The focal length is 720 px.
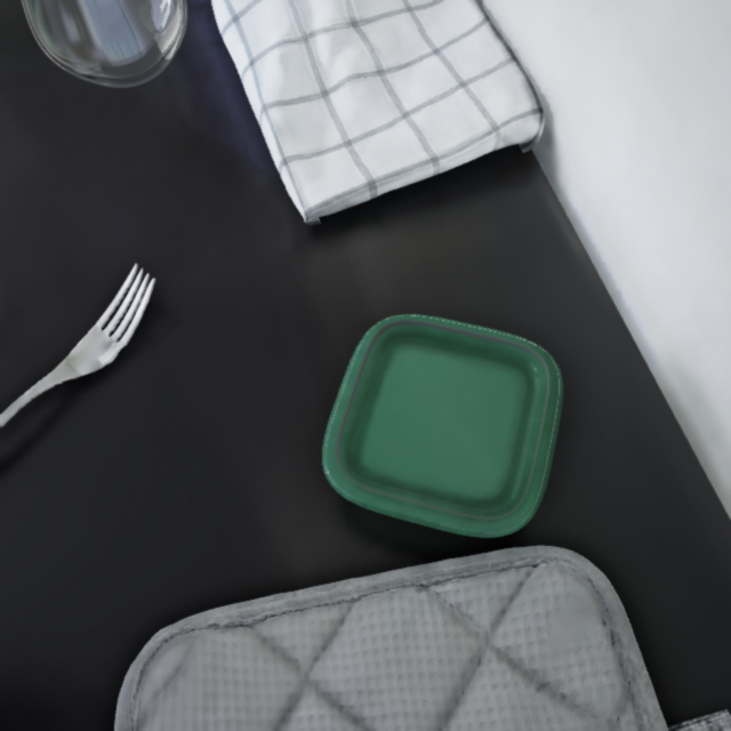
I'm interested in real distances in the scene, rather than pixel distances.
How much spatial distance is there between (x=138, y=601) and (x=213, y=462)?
0.068 m

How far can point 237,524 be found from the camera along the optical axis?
32.2cm

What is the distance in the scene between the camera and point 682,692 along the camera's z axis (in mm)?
281

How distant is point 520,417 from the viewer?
11.64 inches

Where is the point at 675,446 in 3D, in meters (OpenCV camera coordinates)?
(0.140, 0.036, 0.324)

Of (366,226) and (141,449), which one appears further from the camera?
(366,226)

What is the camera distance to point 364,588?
29.9cm

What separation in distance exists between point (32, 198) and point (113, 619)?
0.805 ft

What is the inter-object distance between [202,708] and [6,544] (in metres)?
0.122

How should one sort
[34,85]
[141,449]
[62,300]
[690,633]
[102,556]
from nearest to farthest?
1. [690,633]
2. [102,556]
3. [141,449]
4. [62,300]
5. [34,85]

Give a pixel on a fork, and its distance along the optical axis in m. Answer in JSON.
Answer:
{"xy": [90, 356], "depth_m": 0.361}

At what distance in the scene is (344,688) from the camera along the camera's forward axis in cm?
28.0

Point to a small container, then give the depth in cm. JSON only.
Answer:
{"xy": [370, 347], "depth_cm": 31.1}

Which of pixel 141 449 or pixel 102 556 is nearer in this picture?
pixel 102 556

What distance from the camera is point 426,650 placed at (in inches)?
11.18

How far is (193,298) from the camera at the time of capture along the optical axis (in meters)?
0.375

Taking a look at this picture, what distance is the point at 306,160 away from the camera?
0.397 metres

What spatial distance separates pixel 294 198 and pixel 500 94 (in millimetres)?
125

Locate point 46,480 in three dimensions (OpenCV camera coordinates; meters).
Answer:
(-0.150, 0.054, 0.337)
